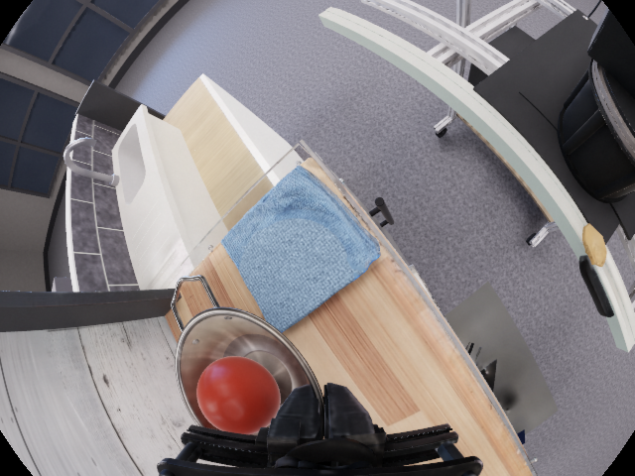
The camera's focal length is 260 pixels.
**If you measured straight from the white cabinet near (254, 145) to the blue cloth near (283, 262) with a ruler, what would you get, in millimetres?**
255 mm

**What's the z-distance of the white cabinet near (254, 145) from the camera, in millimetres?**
380 mm

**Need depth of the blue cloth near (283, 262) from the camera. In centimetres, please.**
20.2 cm

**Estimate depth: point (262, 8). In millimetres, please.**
1131 mm

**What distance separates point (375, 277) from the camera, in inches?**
7.1 in

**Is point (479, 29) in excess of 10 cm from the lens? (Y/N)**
Y

